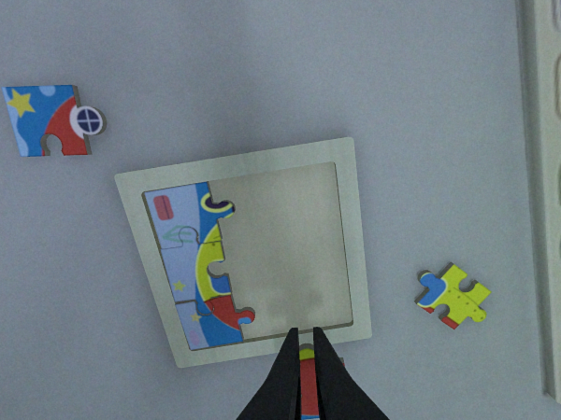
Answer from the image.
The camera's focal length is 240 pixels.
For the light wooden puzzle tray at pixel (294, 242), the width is 11 cm.
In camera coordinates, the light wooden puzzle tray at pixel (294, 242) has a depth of 12 cm.
